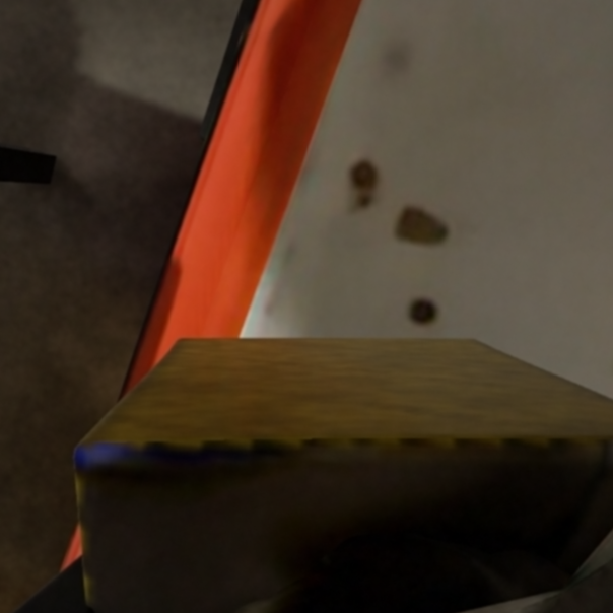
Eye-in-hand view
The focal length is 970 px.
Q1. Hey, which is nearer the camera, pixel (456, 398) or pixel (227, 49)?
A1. pixel (456, 398)

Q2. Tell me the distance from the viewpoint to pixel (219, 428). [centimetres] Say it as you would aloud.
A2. seven centimetres

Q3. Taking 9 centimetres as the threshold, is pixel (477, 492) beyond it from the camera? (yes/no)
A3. no

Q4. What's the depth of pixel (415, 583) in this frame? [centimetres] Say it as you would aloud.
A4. six centimetres

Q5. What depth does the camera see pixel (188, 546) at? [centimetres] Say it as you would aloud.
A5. seven centimetres

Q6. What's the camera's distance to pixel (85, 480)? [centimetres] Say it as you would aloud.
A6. seven centimetres

